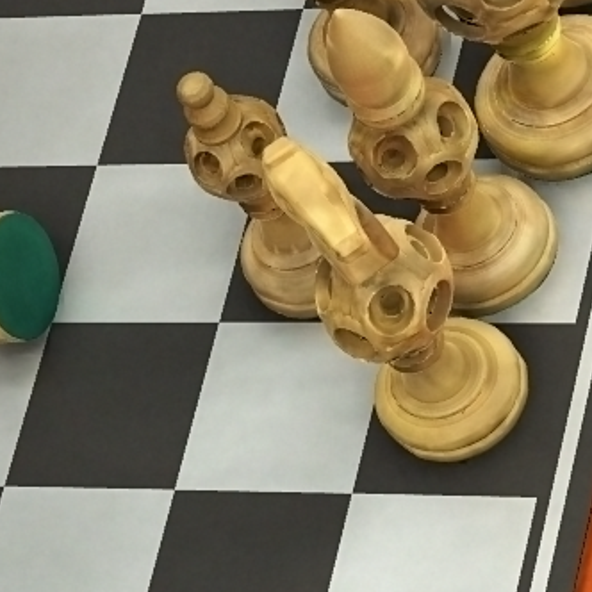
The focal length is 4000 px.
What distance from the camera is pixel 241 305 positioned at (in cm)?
83.2

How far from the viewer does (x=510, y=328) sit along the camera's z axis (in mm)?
803

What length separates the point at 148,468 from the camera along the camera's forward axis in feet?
2.689

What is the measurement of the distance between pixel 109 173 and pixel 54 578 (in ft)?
0.322

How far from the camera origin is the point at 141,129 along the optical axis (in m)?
0.868

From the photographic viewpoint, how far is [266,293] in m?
0.821

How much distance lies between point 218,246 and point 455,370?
0.262 feet

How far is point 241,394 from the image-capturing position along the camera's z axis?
0.820m

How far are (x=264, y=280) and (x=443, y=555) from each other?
0.075m

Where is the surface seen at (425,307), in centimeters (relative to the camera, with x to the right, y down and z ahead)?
(2.4, 0.2, 75.3)

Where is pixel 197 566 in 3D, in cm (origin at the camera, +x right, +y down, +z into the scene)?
(-2.0, 5.4, 80.2)

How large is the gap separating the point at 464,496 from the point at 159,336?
8.5 centimetres

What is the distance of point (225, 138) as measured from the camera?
2.578 feet

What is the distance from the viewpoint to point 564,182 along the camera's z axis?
81.7 centimetres
